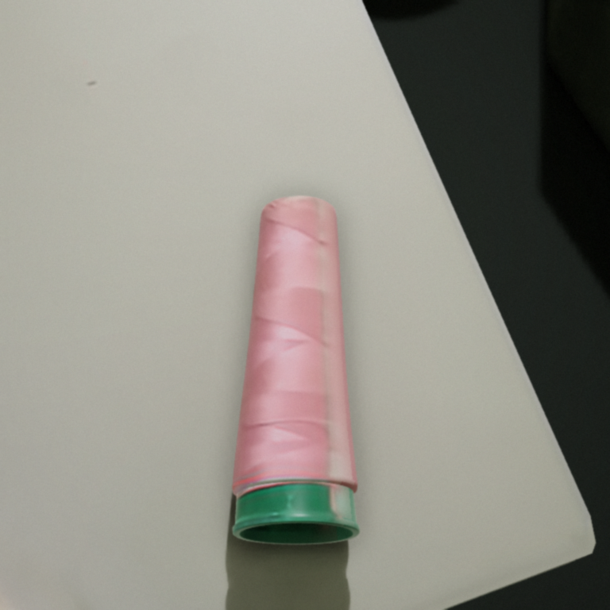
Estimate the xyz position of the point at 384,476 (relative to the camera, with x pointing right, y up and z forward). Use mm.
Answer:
(25, -55, 487)

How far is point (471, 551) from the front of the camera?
48.2 cm

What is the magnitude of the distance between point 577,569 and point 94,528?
832 mm

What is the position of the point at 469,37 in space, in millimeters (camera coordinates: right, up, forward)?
(147, 240, 1361)

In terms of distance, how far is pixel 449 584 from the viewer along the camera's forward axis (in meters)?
0.48

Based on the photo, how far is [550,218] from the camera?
132.1 cm

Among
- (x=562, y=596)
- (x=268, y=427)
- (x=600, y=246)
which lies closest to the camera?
(x=268, y=427)

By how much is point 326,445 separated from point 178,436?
5.8 centimetres

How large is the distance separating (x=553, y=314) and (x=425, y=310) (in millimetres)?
815

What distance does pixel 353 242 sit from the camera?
1.661ft

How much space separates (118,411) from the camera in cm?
48.7

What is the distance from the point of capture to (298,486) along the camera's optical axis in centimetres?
44.7

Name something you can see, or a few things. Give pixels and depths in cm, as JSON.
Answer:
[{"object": "pink thread cone", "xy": [309, 423], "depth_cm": 45.4}]

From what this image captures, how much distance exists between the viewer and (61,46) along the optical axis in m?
0.52

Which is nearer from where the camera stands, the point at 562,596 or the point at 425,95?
the point at 562,596

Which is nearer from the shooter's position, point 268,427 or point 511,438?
point 268,427

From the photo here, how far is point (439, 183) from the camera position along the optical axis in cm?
51.4

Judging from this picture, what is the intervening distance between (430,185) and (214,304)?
0.08 metres
